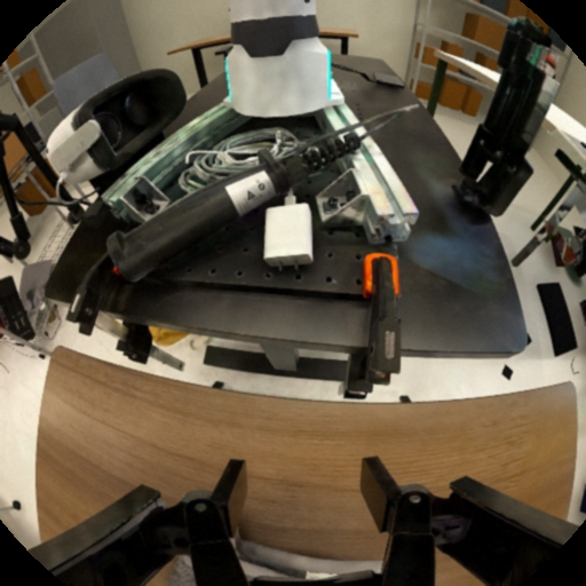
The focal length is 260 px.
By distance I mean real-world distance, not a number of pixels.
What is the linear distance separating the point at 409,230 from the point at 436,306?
0.240 ft

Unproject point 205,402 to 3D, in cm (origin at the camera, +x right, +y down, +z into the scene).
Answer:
(-7.0, 8.7, 18.3)

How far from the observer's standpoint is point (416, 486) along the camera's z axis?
7.3 centimetres

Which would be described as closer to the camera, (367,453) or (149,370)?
(367,453)

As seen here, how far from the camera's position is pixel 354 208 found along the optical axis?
212 millimetres

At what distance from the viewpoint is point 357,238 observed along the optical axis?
0.747 ft

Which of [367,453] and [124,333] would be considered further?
[124,333]

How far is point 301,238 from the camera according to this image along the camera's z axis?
195 mm

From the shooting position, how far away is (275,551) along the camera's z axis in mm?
122

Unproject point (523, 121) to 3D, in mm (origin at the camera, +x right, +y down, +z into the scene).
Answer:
(209, -155, 124)

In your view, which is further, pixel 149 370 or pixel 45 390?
pixel 149 370

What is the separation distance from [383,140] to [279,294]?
31.3 centimetres

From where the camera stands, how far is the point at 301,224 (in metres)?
0.198

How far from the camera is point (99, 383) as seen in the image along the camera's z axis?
0.188m

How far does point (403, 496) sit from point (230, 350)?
0.823 metres

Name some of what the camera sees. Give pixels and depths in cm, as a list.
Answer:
- headset [69,149]: 16.2 cm
- white charger [282,227]: 20.1 cm

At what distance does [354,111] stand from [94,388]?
1.809 ft

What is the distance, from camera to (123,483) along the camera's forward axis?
0.477 feet
